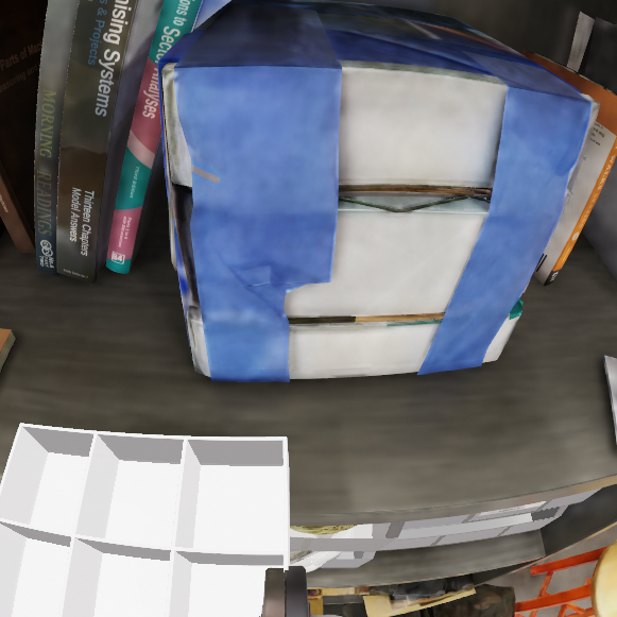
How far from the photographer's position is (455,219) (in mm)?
196

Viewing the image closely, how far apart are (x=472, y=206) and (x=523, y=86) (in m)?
0.063

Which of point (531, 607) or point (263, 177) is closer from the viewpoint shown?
point (263, 177)

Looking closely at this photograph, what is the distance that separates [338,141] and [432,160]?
4.7 centimetres

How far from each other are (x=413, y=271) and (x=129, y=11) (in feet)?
0.659

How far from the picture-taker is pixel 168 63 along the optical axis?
15.2cm

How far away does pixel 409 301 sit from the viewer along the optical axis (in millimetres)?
234

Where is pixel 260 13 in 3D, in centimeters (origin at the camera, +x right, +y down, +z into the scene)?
(-2.9, -19.3, 23.7)

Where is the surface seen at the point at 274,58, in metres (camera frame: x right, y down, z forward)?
(-0.013, -0.100, 0.153)

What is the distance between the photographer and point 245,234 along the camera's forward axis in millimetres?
187

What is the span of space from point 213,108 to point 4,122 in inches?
9.43

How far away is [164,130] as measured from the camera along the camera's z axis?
0.172m

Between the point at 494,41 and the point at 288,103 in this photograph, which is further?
the point at 494,41

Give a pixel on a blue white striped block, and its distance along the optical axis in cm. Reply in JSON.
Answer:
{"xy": [284, 177], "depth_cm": 17.4}

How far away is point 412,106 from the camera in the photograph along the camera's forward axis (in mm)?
163

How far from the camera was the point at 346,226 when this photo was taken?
0.195m

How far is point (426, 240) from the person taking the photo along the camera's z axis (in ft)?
0.669

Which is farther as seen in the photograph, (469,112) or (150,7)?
(150,7)
